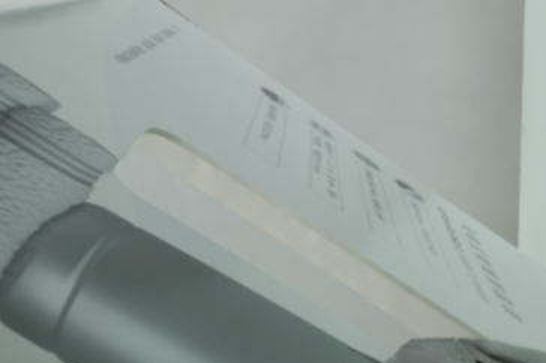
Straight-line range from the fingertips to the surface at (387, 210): 16.4 cm.
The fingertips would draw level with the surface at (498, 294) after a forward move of 12.2 cm.
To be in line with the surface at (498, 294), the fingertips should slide 2.9 cm right.
